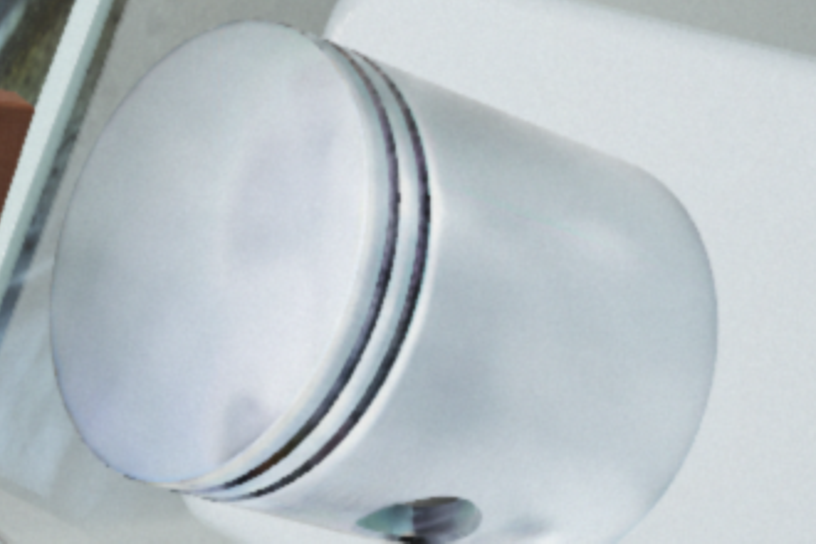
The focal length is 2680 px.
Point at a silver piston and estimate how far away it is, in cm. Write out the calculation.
Location: (253, 236)
Opposite edges: (69, 205), (701, 416)
Size in pixels = sqrt((701 - 69)^2 + (416 - 205)^2) = 666 px
True size ≈ 8.2 cm
Depth = focal length * true size / size in pixels = 2680 * 8.2 / 666 = 33.0 cm
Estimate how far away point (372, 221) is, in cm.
29.4
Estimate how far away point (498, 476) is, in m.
0.315
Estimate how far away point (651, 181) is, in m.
0.343
